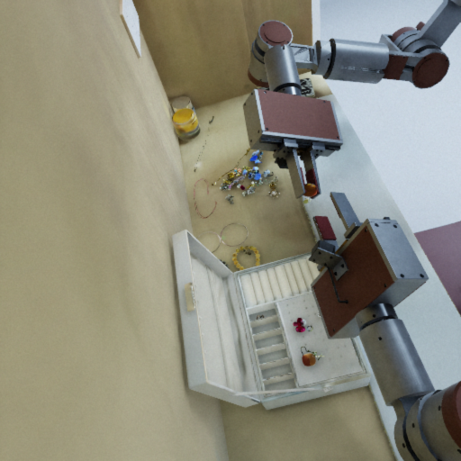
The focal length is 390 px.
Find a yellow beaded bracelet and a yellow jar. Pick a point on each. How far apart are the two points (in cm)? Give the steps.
Yellow beaded bracelet: at (238, 249), depth ≈ 81.2 cm
Yellow jar: at (194, 132), depth ≈ 103.8 cm
Gap in the image plane ≈ 31.8 cm
Depth gap = 103.8 - 81.2 = 22.6 cm
Total distance = sqrt(gap in the image plane^2 + depth gap^2) = sqrt(31.8^2 + 22.6^2) = 39.0 cm
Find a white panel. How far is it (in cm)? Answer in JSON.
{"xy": [131, 13], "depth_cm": 80.3}
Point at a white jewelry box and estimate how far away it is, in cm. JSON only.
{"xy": [215, 348], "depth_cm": 57.8}
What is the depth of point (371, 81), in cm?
76.0
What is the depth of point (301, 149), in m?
0.633
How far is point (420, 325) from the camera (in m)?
0.652
